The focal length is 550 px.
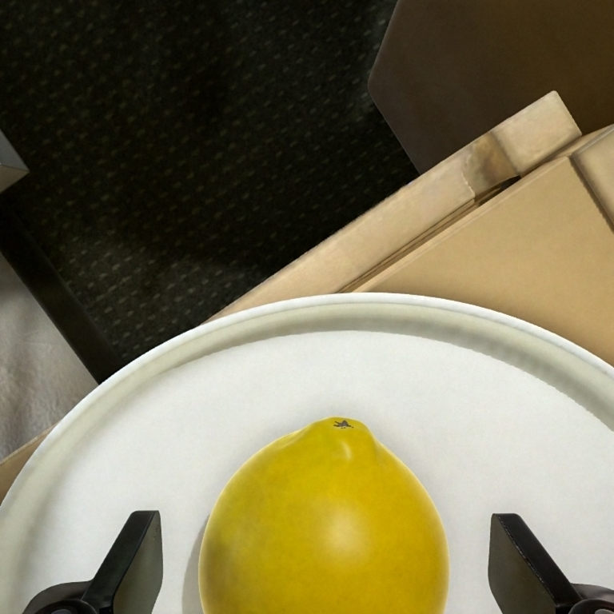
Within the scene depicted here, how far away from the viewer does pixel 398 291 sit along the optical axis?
0.185m

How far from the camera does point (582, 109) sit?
0.343m

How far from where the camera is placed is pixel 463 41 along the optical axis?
433 millimetres

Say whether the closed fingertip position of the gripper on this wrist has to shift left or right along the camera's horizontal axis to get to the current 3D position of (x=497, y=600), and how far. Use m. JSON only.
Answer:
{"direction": "right", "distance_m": 0.043}

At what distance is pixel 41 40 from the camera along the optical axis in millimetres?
864

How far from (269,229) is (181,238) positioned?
0.144 metres

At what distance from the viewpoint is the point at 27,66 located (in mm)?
869

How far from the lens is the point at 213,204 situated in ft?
2.923

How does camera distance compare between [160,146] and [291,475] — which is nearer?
[291,475]

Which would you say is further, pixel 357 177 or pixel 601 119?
pixel 357 177

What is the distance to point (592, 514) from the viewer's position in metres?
0.186

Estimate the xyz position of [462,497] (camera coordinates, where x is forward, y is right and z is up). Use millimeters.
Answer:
(186, 53, -64)

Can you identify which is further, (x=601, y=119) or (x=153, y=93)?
(x=153, y=93)

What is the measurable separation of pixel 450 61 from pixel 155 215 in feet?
1.841

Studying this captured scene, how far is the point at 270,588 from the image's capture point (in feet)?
0.416

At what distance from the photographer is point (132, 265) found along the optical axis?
2.966ft

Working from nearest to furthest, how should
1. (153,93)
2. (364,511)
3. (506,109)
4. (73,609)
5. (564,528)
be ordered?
1. (73,609)
2. (364,511)
3. (564,528)
4. (506,109)
5. (153,93)

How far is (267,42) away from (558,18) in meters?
0.637

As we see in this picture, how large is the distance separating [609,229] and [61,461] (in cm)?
19.7

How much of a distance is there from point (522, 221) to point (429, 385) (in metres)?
0.062

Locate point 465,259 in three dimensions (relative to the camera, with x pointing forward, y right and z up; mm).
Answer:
(184, 53, 16)

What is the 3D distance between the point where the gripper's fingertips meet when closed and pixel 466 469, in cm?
5.5

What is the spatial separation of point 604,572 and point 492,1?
1.109 ft

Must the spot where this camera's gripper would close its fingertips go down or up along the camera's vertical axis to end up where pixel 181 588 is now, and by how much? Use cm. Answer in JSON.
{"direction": "down", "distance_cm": 3.7}

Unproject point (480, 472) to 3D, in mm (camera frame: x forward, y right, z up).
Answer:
(185, 58, -55)

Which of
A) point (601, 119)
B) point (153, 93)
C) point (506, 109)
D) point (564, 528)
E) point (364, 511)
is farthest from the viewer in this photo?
point (153, 93)

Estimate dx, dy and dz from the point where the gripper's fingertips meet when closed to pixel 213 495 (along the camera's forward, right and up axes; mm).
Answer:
(28, -37, -4)
